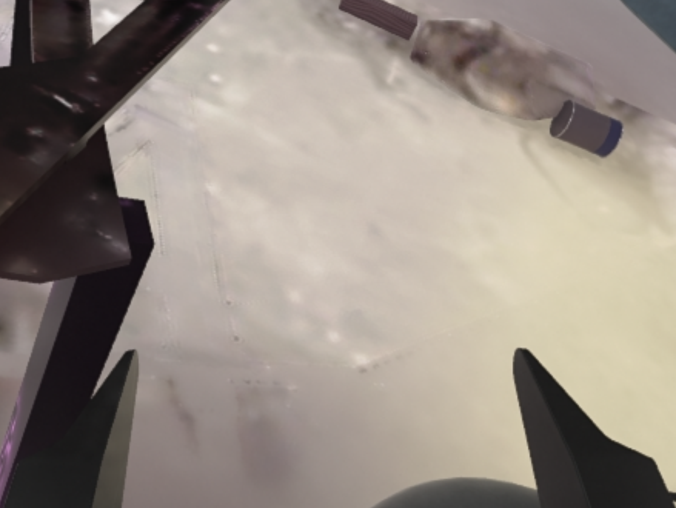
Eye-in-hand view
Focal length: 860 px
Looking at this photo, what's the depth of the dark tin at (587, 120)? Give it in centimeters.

186.5 centimeters

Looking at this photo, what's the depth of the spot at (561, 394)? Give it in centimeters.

14.8 centimeters

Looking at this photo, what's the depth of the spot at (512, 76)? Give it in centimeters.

184.1 centimeters

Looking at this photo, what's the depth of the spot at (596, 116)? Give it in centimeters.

187.8 centimeters

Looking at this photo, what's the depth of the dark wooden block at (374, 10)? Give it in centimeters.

192.2 centimeters

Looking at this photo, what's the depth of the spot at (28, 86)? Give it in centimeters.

36.7 centimeters

